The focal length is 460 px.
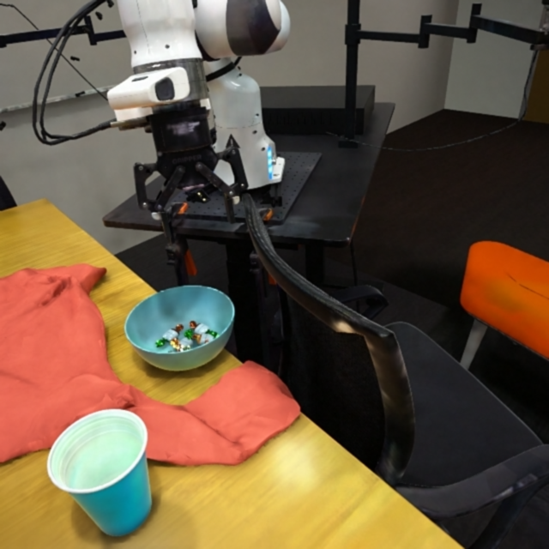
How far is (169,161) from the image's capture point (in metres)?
0.60

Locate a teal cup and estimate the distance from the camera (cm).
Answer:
(117, 487), 44.2 cm

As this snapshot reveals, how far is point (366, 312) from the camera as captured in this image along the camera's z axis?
1.17 m

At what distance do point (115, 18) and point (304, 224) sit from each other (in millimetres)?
1748

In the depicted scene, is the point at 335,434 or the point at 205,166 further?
the point at 335,434

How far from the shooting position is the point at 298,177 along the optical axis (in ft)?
3.95

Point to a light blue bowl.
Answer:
[149,321]

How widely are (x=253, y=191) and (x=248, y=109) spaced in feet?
0.69

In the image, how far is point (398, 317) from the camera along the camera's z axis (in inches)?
76.57

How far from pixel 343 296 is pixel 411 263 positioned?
130.0 centimetres

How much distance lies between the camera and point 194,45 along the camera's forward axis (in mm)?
553

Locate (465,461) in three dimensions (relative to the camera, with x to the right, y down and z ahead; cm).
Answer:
(35.2, 34.4, 84.1)

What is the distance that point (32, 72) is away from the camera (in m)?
1.95

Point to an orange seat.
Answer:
(517, 315)

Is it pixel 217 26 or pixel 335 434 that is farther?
pixel 335 434

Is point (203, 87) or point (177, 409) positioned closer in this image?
point (203, 87)

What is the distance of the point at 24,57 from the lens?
6.281 feet

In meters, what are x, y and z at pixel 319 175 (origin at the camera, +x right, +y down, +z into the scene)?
(0.123, -0.270, 1.245)

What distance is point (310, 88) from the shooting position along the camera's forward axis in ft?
5.79

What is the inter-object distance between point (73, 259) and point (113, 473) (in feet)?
2.02
